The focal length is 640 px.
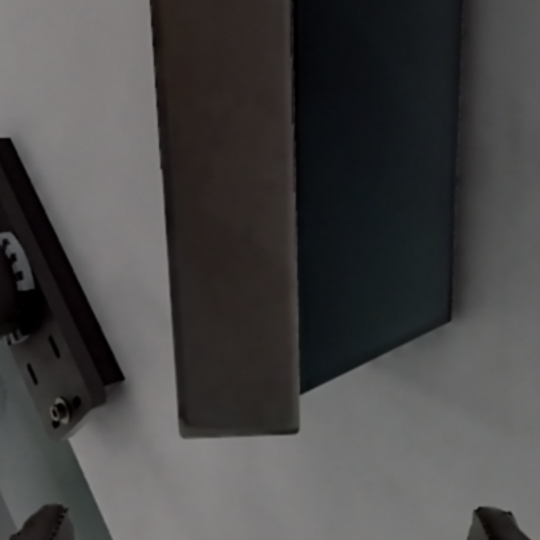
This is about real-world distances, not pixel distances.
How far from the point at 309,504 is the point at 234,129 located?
20.4cm

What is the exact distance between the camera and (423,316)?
20.7cm

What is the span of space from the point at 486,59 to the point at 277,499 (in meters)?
0.21

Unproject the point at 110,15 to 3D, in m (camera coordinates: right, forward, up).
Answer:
(-0.081, 0.325, 0.128)

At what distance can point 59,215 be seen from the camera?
1.285 feet

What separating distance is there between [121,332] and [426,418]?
194 mm

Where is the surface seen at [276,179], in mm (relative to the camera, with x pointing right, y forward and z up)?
(1, 138, 19)

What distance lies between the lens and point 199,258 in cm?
14.1

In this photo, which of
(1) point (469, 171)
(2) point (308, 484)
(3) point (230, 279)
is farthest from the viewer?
(2) point (308, 484)

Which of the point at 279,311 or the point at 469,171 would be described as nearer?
the point at 279,311

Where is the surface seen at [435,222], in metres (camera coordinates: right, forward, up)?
(0.052, 0.206, 0.015)

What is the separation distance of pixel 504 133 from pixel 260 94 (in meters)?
0.10

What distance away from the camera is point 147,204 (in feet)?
1.08

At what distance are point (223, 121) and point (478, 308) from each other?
0.12 metres

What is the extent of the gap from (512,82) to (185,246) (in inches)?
4.74

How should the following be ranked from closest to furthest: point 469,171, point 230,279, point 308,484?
1. point 230,279
2. point 469,171
3. point 308,484

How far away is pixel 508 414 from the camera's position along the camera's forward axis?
0.22 meters

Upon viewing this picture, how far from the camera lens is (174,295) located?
0.14 metres

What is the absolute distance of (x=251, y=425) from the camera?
149 mm

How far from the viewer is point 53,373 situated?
37.4 cm

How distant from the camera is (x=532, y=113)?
19.6 centimetres

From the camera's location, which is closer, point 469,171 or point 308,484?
point 469,171
